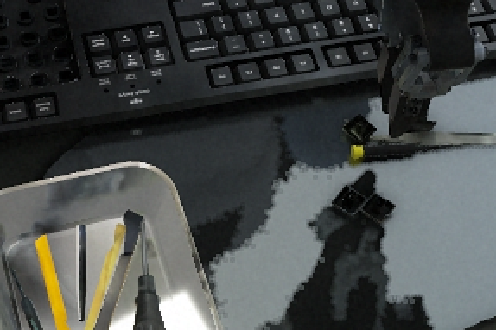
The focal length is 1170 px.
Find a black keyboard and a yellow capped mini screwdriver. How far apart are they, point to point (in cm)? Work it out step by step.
Black keyboard: pixel (171, 50), depth ≈ 78.0 cm
Yellow capped mini screwdriver: pixel (391, 149), depth ≈ 75.5 cm
Difference across the image ≈ 15.7 cm
Depth difference = 78.0 − 75.5 = 2.5 cm
Straight-line distance = √(difference across the image² + depth difference²) = √(15.7² + 2.5²) = 15.9 cm
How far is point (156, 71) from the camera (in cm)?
77.0
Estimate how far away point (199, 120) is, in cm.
77.1
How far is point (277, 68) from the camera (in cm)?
77.7
